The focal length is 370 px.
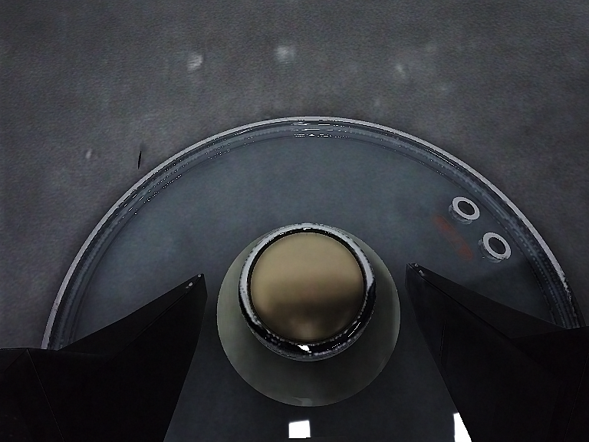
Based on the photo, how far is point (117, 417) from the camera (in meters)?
0.080

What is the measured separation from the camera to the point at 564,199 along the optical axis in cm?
19.7

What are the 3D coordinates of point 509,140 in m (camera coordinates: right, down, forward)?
(0.126, -0.047, 0.216)

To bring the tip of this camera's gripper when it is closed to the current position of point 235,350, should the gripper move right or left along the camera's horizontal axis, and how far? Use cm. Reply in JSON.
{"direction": "left", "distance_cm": 2.5}

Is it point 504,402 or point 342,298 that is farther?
point 342,298

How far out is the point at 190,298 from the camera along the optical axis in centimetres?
11.6

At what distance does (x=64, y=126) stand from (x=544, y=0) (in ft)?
1.151

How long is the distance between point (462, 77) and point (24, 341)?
0.953ft

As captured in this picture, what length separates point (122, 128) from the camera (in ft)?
0.768

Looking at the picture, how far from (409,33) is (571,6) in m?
0.122

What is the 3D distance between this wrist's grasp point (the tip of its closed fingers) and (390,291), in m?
0.034

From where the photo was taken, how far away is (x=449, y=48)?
10.00 inches

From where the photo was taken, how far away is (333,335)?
0.110 metres

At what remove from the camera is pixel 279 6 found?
0.284 m

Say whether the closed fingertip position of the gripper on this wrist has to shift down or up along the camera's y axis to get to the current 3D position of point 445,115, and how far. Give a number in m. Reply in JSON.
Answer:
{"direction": "up", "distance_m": 0.087}

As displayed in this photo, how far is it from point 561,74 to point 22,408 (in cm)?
30.7

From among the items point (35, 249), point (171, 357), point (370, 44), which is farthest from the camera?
point (370, 44)

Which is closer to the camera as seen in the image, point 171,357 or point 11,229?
point 171,357

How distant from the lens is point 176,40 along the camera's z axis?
0.271 m

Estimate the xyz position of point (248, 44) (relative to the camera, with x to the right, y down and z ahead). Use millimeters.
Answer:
(-33, -127, 265)

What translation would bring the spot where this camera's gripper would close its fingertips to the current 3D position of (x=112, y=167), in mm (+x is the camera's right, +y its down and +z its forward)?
(-113, -54, 84)

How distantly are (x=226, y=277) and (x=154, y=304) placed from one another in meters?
0.043

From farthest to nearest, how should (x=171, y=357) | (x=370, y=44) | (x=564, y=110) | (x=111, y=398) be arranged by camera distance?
(x=370, y=44)
(x=564, y=110)
(x=171, y=357)
(x=111, y=398)

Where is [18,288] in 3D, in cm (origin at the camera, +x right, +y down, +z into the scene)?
(-14.1, 3.5, 18.8)

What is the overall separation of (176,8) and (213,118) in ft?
0.403

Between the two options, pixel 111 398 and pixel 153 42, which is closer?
pixel 111 398

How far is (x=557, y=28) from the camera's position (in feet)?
0.848
